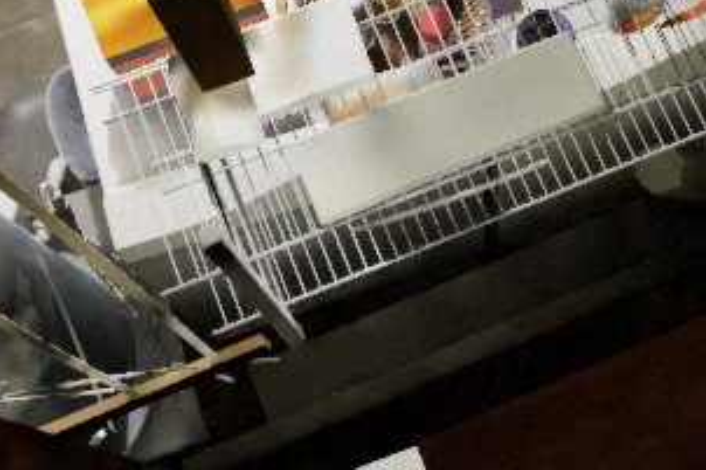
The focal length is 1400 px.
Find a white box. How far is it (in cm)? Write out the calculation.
Location: (323, 45)
Opposite edges: (287, 11), (319, 102)
Apparent size = sqrt((319 - 287)^2 + (102 - 11)^2) = 96 px
Physical size: about 12.8 cm
Depth = focal length * physical size / apparent size = 1400 * 12.8 / 96 = 186.7 cm
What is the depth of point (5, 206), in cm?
258.3
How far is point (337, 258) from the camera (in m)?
2.98
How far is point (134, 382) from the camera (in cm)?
289.7
